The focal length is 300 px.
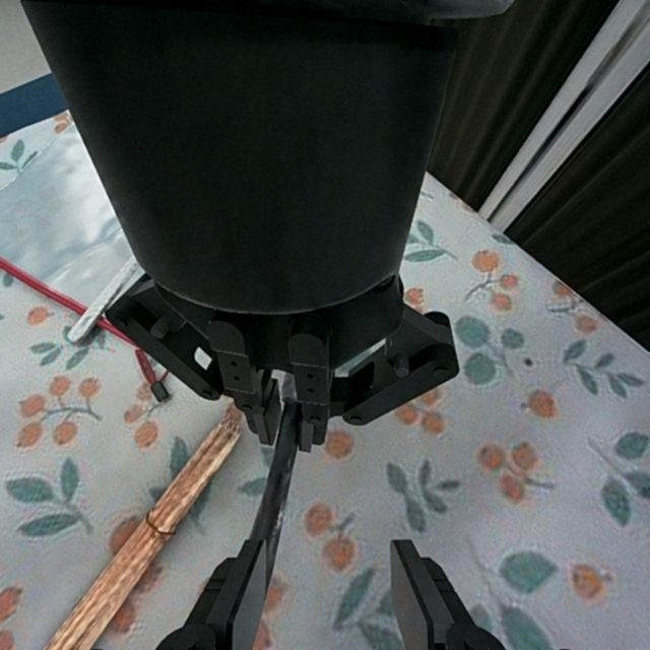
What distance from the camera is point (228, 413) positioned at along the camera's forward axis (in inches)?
10.85

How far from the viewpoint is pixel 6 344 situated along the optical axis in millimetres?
302

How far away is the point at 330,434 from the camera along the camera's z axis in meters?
0.27

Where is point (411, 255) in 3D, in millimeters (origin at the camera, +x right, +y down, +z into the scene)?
(96, -77, 334)

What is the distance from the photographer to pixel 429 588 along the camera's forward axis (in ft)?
0.26

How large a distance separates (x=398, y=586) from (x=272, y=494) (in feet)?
0.26

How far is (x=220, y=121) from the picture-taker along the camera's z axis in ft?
0.13

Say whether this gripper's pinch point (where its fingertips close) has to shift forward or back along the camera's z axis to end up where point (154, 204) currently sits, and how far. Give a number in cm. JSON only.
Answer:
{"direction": "back", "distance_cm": 5.1}

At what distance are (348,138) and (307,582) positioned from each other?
0.961ft

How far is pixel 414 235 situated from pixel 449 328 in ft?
0.86

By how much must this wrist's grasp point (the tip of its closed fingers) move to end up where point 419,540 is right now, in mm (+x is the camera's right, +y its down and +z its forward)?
(74, 88, 139)

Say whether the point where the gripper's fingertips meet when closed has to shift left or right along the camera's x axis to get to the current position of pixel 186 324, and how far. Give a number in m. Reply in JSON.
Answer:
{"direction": "left", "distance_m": 0.061}

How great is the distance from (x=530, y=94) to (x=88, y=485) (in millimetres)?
699

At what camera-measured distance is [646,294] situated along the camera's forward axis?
565 mm

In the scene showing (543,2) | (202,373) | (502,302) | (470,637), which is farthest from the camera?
(543,2)

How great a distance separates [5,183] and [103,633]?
0.50 m

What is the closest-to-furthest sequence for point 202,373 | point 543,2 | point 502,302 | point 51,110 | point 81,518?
point 202,373
point 81,518
point 502,302
point 543,2
point 51,110

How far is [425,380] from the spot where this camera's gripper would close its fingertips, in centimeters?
7.4

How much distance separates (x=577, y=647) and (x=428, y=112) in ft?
1.16

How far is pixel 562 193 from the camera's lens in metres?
0.49

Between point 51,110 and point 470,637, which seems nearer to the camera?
point 470,637

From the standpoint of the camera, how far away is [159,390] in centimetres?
27.8

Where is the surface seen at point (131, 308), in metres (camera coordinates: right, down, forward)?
(-0.071, -0.006, 0.110)

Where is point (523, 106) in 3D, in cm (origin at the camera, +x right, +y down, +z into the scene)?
(29.2, -32.2, 44.2)

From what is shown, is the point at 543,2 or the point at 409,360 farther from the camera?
the point at 543,2

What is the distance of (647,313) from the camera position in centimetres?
59.8

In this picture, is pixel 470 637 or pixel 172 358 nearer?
pixel 470 637
